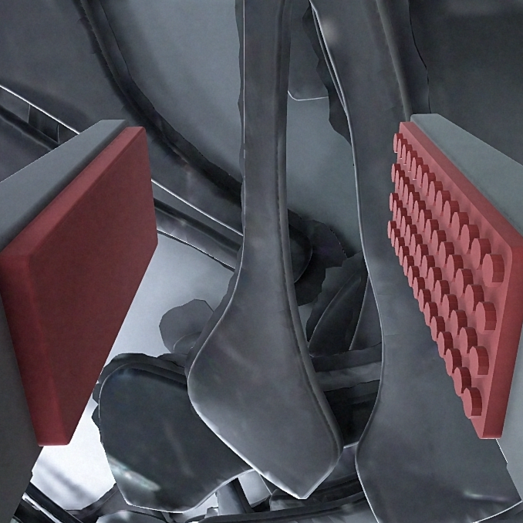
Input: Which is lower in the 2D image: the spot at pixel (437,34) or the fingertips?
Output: the fingertips
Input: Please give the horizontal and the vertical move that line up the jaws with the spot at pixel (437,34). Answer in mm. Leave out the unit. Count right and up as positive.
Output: 43, 19
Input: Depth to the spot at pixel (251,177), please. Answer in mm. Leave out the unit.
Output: 189
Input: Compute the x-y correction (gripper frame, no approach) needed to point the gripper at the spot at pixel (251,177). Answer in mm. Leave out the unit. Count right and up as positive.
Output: -6, -22
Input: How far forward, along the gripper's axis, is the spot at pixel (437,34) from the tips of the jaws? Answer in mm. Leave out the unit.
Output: 71
